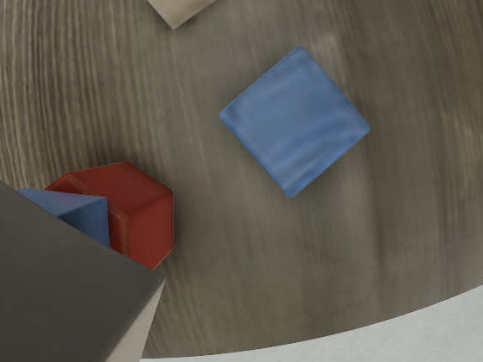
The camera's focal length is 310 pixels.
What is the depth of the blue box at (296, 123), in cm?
8.0
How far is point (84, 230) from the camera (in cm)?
6.2
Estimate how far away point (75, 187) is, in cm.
7.4
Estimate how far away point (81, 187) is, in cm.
7.4
